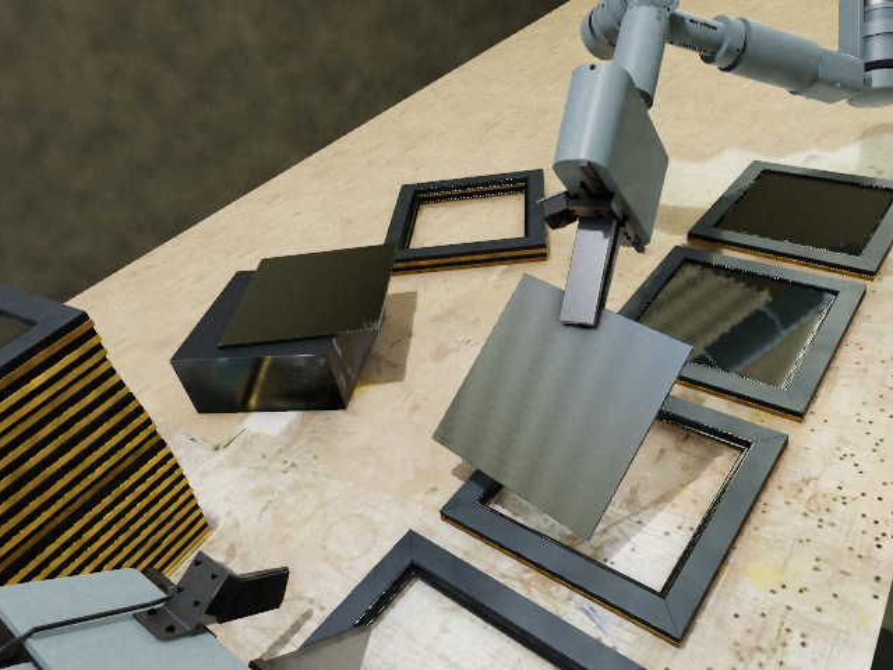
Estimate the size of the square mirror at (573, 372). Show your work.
Real size: about 15.9 cm
Edge pixels: (510, 489), (608, 309)
Apparent size = sqrt((608 - 510)^2 + (489 - 309)^2) = 205 px
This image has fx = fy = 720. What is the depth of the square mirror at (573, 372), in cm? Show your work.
Distance = focal length * real size / apparent size = 720 * 15.9 / 205 = 55.8 cm
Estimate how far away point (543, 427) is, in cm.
55.6
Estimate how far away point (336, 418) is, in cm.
70.8
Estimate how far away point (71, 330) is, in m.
0.466
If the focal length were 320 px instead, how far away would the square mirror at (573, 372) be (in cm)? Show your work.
Distance = focal length * real size / apparent size = 320 * 15.9 / 205 = 24.8 cm
